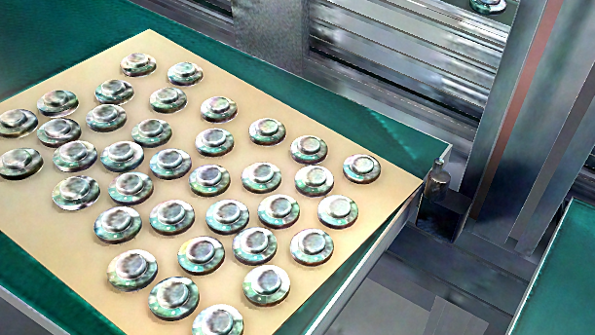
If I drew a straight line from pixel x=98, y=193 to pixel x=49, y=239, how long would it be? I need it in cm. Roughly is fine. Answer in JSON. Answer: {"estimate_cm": 5}
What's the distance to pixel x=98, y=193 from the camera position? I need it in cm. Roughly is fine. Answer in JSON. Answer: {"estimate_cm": 43}
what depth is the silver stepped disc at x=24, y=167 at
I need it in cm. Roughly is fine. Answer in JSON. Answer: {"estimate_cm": 45}
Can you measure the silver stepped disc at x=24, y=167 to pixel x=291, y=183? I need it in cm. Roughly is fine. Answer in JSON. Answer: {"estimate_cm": 21}
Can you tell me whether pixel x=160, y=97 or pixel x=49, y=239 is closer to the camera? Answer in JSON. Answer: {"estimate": "pixel x=49, y=239"}
